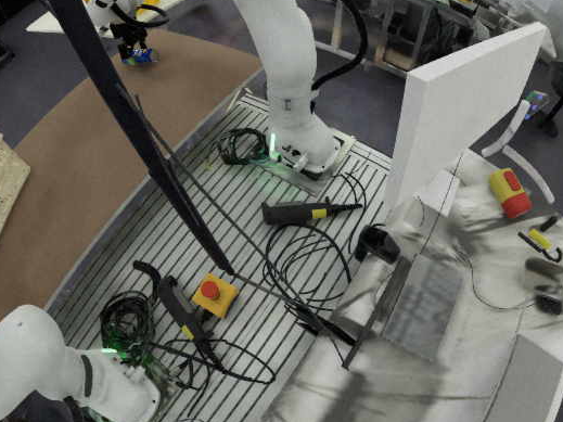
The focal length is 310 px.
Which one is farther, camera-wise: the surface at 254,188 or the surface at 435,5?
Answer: The surface at 435,5.
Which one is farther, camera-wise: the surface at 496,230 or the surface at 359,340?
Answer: The surface at 496,230.
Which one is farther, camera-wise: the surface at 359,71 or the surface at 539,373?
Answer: The surface at 359,71.
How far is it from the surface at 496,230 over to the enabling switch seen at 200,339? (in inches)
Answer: Around 31.0 inches.
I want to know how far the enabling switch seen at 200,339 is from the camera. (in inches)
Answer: Around 24.1 inches.
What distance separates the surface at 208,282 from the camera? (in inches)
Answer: Around 24.7 inches.
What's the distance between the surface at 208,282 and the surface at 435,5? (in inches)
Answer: Around 80.9 inches.
